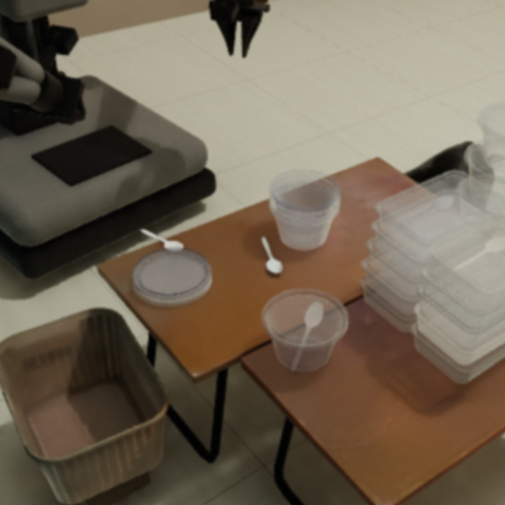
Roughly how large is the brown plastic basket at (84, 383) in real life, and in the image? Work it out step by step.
Real size ≈ 27.7 cm
Edges: (51, 321), (124, 481)
Size in pixels = sqrt((124 - 51)^2 + (481 - 321)^2) = 176 px
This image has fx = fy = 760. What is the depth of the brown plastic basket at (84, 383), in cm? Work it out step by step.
Distance = focal length * real size / size in pixels = 760 * 27.7 / 176 = 119.6 cm
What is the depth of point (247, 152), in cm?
204.7
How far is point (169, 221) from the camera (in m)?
1.78
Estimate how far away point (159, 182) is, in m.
1.65
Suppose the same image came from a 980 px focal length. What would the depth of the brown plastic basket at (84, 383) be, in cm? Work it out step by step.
Distance = focal length * real size / size in pixels = 980 * 27.7 / 176 = 154.2 cm
